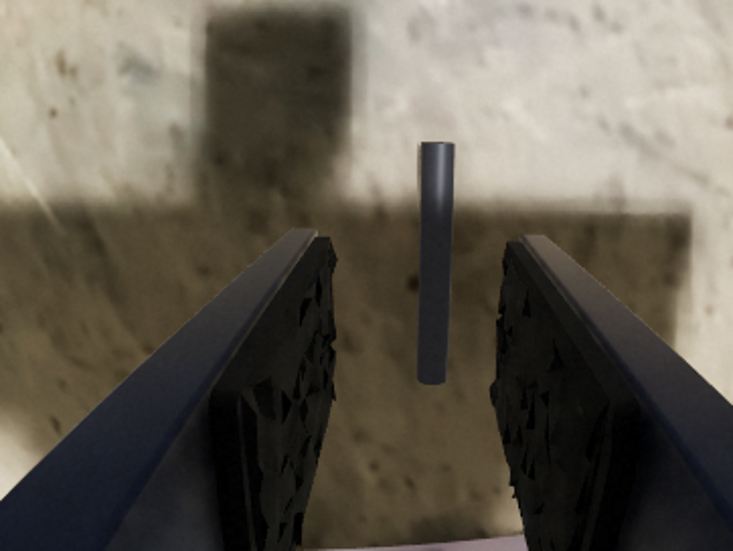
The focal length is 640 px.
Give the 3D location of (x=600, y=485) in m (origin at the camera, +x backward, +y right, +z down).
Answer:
(-0.040, 0.016, 0.014)

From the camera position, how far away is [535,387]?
0.206 ft

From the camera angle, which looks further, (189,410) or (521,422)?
(521,422)

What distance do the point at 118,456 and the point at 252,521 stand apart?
16mm

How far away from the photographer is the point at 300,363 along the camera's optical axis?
0.062m

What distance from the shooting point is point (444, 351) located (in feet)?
0.387

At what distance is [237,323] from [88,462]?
0.87 inches

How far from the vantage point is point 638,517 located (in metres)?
0.037

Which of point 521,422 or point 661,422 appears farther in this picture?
point 521,422

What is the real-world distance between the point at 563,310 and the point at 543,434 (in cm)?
1.2

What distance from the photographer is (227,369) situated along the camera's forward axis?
4.4cm

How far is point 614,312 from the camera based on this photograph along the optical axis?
54 mm

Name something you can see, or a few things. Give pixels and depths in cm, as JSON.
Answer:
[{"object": "small dark stick", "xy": [436, 274], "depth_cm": 11.3}]

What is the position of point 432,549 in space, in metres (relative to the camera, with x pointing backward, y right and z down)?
(-0.131, 0.014, 0.061)

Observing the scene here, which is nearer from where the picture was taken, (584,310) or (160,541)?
(160,541)

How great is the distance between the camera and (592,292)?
60 millimetres

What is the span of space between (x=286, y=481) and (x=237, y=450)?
16 millimetres

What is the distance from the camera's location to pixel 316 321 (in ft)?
0.242
